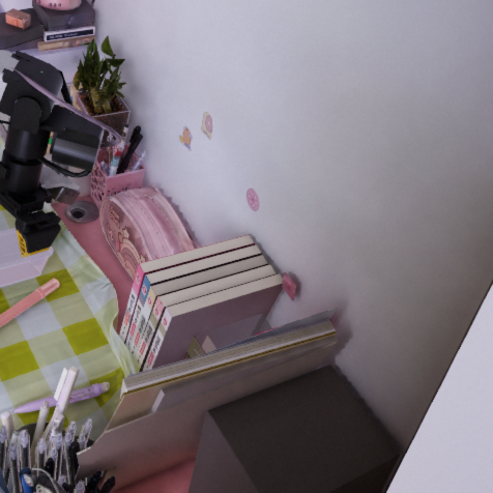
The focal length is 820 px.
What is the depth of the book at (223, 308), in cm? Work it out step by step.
Actual span ≈ 19.7 cm
Edge pixels: (152, 345), (288, 275)
Span in the image = √((288 − 152)² + (345 − 275)²) = 153 px
Distance = focal length × actual span ÷ span in the image = 820 × 19.7 ÷ 153 = 105.6 cm
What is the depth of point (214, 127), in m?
1.17
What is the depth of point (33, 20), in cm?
140.5
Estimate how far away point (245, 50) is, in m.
1.05
